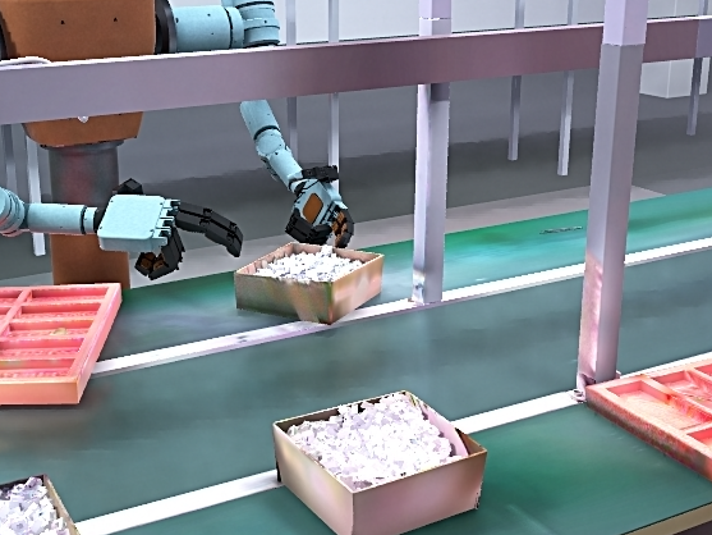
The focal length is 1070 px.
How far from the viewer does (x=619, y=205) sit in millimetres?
1535

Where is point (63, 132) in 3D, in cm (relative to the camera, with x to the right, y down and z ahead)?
(-55.2, -25.4, 198.2)

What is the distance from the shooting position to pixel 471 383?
1681 millimetres

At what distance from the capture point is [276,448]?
4.426 ft

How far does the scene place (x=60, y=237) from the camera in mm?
2094

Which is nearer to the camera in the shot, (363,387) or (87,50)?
(363,387)

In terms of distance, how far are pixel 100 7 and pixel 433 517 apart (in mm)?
1172

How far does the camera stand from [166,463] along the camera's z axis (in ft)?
4.675

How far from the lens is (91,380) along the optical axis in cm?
167.2

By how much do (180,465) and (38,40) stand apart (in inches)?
35.53

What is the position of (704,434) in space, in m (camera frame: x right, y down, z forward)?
(0.468, 0.224, 1.463)

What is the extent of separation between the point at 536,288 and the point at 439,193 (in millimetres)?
313

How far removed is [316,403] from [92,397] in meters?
0.342

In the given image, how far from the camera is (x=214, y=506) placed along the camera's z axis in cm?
131.2

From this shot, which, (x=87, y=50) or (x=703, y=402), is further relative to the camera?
(x=87, y=50)

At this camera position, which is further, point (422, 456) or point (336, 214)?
point (336, 214)

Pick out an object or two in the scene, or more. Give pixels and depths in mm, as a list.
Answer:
- cardboard box (340,295): 1893 mm
- grey upright post (603,210): 1532 mm

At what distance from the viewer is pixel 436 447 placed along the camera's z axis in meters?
1.330
